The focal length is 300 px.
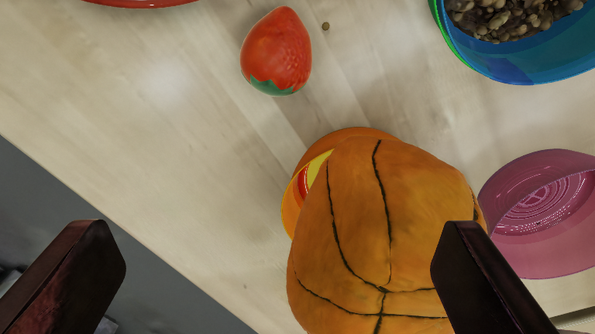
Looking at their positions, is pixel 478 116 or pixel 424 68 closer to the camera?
pixel 424 68

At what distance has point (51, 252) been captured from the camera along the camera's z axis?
6.4cm

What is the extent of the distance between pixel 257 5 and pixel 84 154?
0.610 ft

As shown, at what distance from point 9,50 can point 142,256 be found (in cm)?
182.1

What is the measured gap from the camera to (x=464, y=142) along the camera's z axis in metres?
0.242

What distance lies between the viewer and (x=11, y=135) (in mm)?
237

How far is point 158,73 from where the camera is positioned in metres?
0.211

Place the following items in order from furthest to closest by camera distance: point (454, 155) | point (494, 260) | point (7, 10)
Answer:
point (454, 155)
point (7, 10)
point (494, 260)

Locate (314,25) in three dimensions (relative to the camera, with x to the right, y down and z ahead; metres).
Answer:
(0.011, -0.092, 0.194)

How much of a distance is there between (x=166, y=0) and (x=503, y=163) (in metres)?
0.276

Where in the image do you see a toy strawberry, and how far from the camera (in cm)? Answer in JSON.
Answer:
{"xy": [266, 56], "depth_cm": 16.3}

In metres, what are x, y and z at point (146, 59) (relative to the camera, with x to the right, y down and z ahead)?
(-0.104, -0.074, 0.205)

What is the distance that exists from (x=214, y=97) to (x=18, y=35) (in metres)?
0.129

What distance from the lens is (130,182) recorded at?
264mm

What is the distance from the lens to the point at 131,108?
22.5cm

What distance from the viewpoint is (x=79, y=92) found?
0.715ft

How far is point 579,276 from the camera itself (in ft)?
1.109

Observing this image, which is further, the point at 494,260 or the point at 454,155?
the point at 454,155
